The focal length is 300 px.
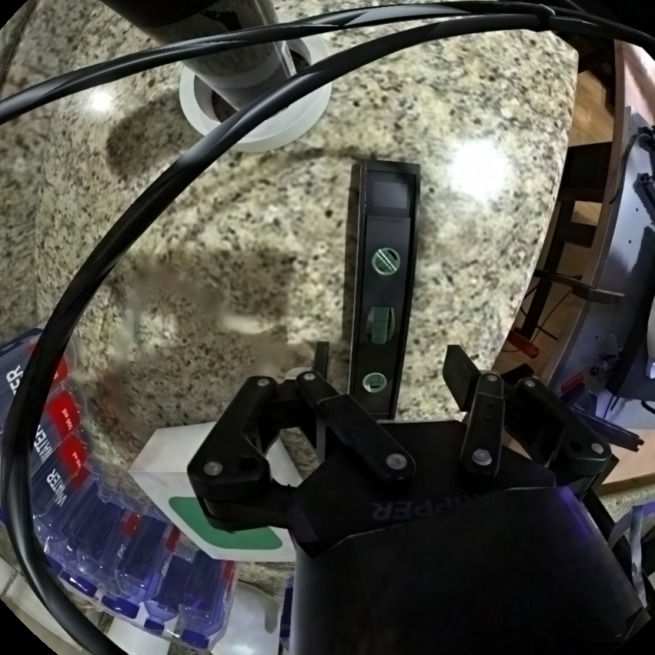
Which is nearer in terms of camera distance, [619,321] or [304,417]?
[304,417]

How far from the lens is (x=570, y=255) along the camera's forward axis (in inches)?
38.91

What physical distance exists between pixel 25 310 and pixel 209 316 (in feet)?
0.789

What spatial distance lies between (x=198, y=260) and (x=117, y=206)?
0.092 m

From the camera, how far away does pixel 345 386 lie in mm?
246

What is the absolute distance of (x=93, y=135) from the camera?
6.65 inches

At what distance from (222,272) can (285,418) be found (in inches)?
5.36

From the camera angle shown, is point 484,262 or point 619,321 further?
point 619,321

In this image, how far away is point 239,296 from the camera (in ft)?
0.723

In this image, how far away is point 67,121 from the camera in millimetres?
160

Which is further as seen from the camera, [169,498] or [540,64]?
[169,498]

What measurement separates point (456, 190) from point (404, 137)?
0.052m

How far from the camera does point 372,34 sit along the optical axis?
14.1cm

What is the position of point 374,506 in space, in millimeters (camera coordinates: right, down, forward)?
(11, 45, 66)

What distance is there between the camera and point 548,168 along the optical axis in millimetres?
170

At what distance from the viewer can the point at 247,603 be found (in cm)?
37.2

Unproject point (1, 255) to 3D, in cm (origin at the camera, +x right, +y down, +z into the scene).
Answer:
(-31.5, -6.3, 16.2)
